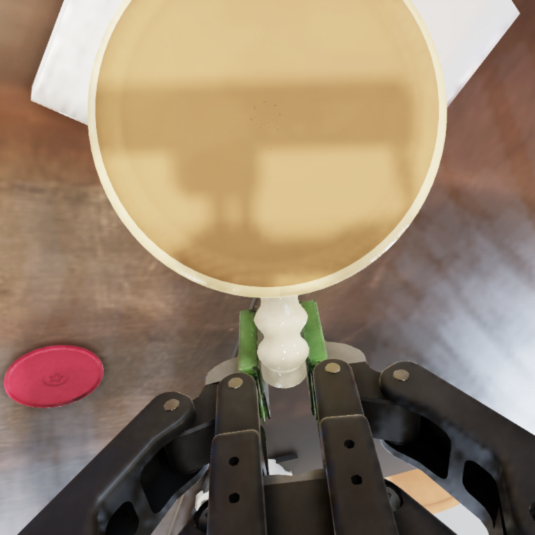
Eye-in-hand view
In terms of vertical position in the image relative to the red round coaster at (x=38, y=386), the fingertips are further up.
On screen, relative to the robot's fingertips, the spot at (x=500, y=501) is lower.
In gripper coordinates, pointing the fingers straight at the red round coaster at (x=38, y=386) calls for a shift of 0.231 metres to the left and 0.205 metres down.
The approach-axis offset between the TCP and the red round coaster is 0.193 metres.
